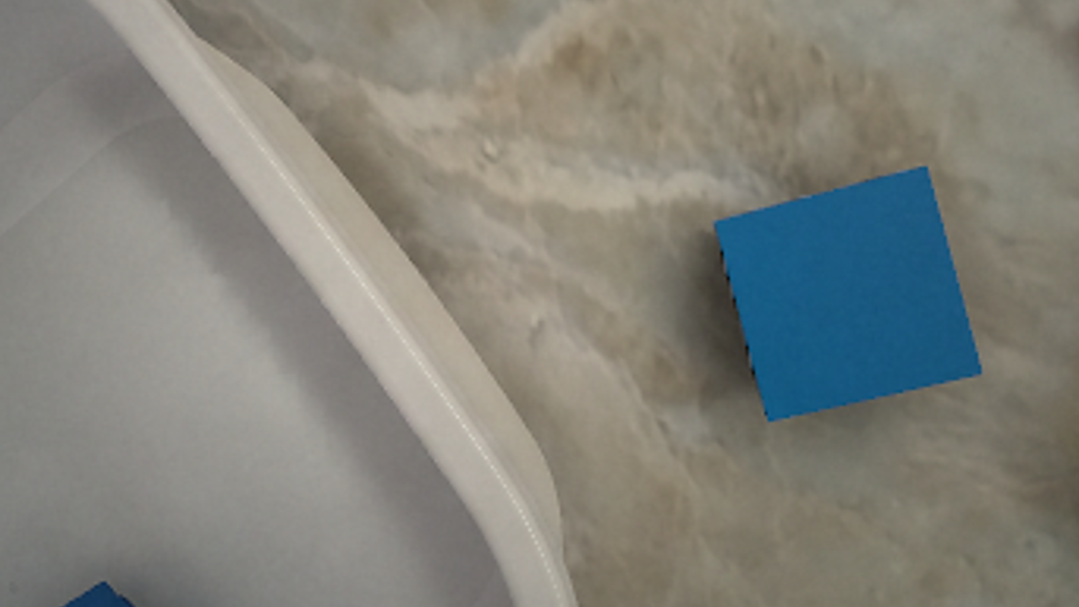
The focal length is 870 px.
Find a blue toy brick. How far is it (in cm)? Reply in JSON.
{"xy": [810, 338], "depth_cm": 13.1}
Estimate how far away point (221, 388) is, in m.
0.17
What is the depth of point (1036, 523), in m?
0.15
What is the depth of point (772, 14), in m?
0.15
